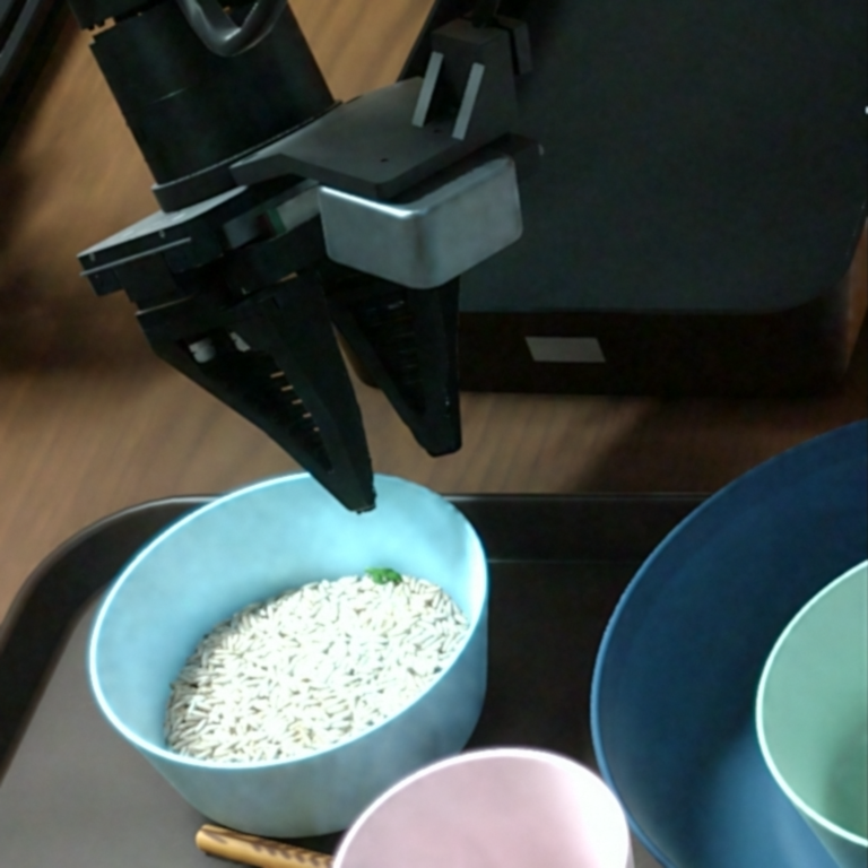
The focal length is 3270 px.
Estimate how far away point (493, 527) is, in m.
1.009
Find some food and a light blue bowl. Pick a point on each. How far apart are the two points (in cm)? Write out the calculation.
Food: pixel (191, 705), depth ≈ 97.6 cm
Light blue bowl: pixel (161, 602), depth ≈ 98.4 cm
Difference in the image plane ≈ 3.2 cm
Depth difference = 98.4 - 97.6 = 0.8 cm
Straight-line distance = √(difference in the image plane² + depth difference²) = √(3.2² + 0.8²) = 3.3 cm
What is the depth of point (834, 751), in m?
0.897
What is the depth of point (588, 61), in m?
1.197
